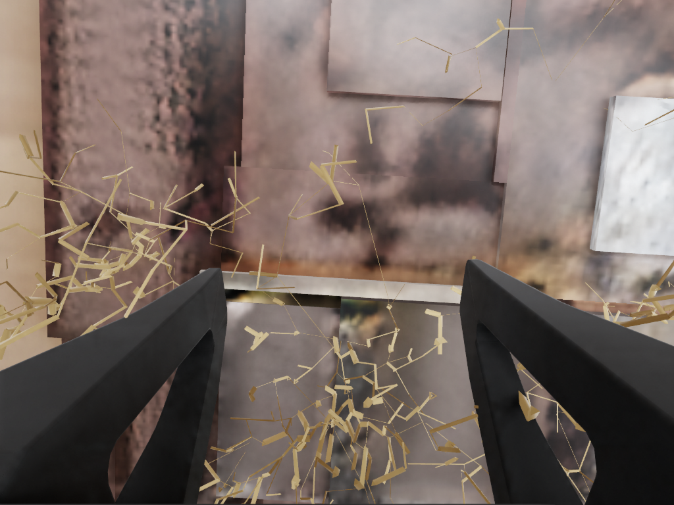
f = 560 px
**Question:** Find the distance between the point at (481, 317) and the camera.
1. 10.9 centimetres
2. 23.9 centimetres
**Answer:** 1

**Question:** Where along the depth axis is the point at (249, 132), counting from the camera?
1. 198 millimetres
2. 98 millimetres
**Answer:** 1

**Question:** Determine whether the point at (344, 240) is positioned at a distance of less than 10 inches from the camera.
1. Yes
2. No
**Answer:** 1

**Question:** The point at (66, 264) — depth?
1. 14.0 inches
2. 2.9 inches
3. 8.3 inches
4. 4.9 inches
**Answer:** 3

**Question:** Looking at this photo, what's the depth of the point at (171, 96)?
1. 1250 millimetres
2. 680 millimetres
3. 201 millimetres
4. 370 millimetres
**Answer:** 3

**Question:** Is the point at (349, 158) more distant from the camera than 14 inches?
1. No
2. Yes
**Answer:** 1

